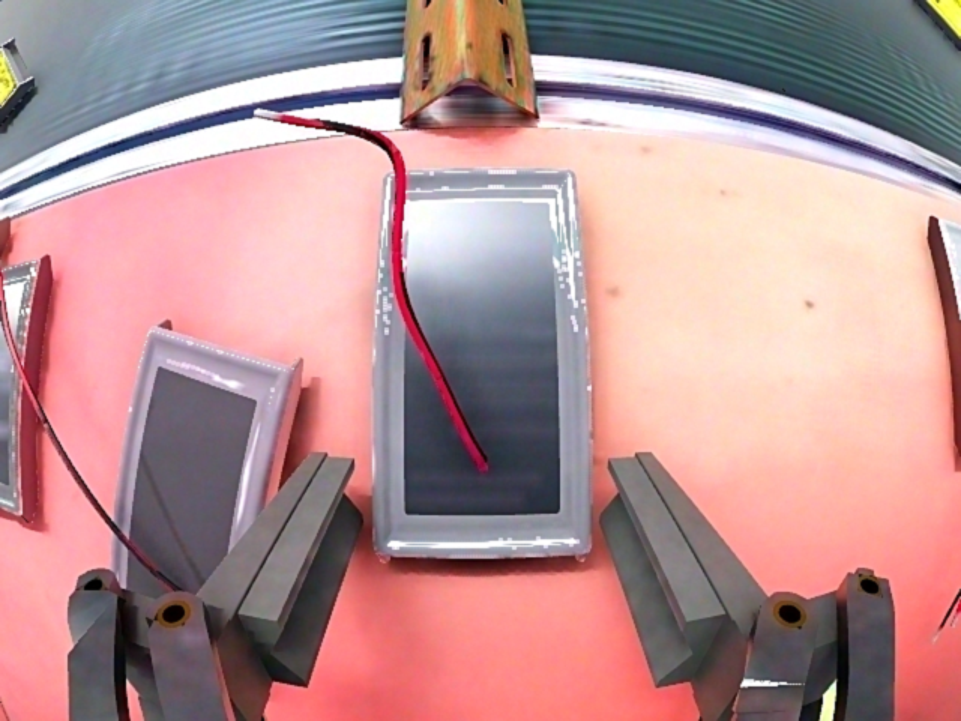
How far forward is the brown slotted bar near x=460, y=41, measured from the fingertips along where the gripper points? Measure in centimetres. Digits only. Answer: 4.7
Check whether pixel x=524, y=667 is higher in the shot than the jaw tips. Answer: no
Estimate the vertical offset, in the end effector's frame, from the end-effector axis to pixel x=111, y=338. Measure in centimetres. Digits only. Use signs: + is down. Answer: -3.5
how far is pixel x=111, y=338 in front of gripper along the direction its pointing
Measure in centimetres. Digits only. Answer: 2.5
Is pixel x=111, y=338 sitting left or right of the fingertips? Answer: left
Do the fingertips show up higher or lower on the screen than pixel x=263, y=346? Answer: lower
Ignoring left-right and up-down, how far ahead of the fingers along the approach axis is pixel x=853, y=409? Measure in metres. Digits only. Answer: 0.012
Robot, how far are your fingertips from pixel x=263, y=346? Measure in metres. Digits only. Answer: 0.080
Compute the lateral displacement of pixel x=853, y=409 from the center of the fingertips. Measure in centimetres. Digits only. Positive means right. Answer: 14.1
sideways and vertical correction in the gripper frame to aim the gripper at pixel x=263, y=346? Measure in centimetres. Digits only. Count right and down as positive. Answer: [-7.0, -3.2]
